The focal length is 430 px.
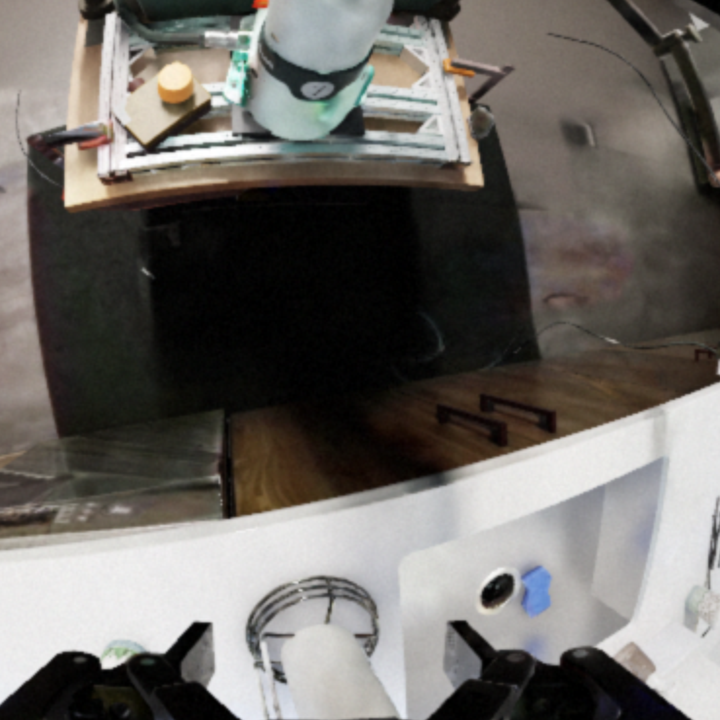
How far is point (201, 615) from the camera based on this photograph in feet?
1.328

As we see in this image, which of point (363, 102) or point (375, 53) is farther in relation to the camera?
point (375, 53)

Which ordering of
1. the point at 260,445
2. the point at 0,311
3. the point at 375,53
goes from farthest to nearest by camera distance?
the point at 0,311, the point at 260,445, the point at 375,53

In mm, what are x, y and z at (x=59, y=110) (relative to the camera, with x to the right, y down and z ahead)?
(-945, -857, 998)

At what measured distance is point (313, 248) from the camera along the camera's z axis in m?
1.274

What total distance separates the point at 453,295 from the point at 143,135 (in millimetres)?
1158

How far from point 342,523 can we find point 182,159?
0.473 m

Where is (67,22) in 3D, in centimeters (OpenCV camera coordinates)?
(-99.5, -127.1, 95.4)

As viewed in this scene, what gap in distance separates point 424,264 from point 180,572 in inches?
47.34

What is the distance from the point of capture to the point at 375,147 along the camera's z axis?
529 millimetres

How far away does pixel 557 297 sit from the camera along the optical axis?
5.194 feet

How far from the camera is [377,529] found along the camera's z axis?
1.511 ft

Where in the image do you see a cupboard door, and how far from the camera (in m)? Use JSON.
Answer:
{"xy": [652, 377], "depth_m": 0.947}

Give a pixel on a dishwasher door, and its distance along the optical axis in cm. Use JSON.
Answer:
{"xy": [96, 475], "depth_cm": 63.2}

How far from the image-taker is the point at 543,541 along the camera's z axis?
0.769 metres

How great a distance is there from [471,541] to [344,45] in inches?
29.63

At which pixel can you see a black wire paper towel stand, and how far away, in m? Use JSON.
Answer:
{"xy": [369, 607], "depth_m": 0.433}

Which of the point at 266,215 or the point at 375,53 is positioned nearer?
the point at 375,53

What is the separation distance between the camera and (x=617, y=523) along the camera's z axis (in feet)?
2.506

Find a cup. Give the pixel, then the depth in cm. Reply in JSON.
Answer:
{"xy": [709, 600], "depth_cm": 67.9}

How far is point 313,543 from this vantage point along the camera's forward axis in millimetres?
439
